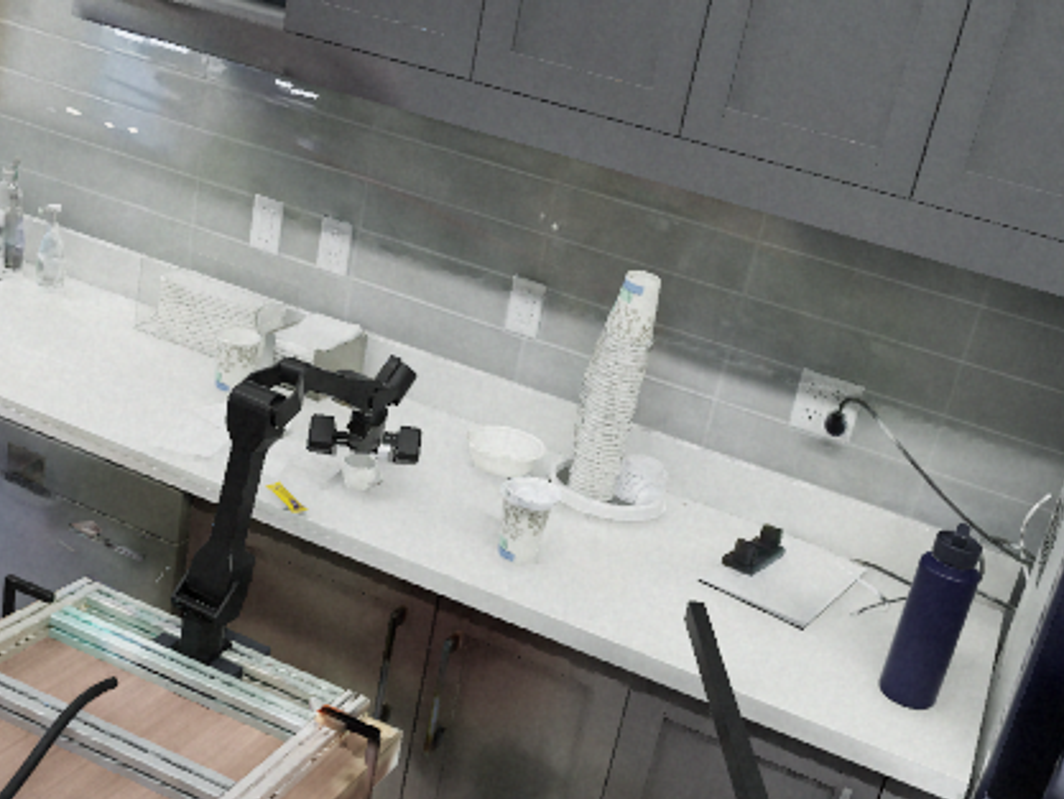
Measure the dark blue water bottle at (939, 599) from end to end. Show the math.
Real span ≈ 29.9 cm
Edges: (901, 706), (966, 523)
Apparent span = √((966 - 901)² + (706 - 523)²) = 194 px
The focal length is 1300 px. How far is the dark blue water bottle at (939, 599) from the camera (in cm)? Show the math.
Distance = focal length · real span / apparent span = 1300 · 29.9 / 194 = 200.4 cm
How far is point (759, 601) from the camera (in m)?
2.17
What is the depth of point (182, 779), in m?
1.60
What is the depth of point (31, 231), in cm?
295.5
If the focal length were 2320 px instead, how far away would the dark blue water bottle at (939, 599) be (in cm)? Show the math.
Distance = focal length · real span / apparent span = 2320 · 29.9 / 194 = 357.6 cm
